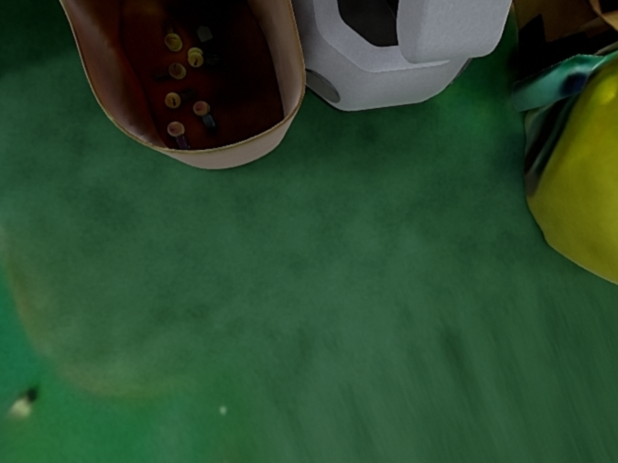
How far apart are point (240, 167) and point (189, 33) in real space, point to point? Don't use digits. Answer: Forty-two centimetres.
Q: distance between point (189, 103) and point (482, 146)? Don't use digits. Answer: Ninety-two centimetres.
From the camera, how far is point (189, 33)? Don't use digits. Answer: One hundred thirty-two centimetres.
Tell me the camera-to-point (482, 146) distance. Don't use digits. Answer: One hundred forty-six centimetres.
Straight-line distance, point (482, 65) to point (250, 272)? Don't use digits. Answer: Ninety-eight centimetres.
